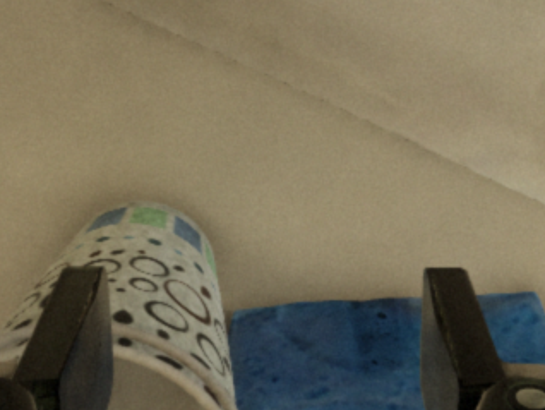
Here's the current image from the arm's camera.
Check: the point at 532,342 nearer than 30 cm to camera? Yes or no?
No.
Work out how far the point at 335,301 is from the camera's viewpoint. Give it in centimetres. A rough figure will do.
41
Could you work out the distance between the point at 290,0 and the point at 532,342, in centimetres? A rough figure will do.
14
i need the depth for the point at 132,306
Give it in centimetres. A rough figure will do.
30
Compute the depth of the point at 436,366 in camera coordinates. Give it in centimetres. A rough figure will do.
15
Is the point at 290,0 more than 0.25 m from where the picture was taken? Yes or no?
Yes.
